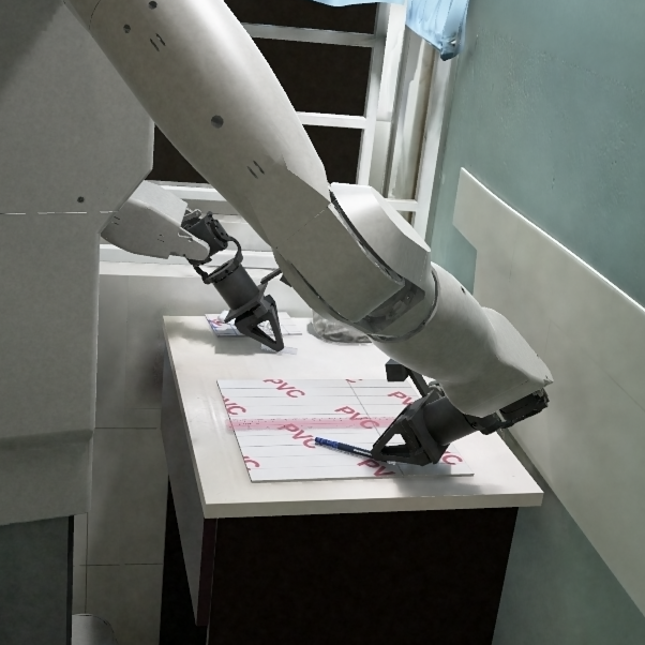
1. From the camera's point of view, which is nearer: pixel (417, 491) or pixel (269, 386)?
Pixel (417, 491)
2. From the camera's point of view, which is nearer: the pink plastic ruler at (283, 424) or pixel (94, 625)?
The pink plastic ruler at (283, 424)
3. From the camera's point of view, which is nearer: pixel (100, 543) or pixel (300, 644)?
Pixel (300, 644)
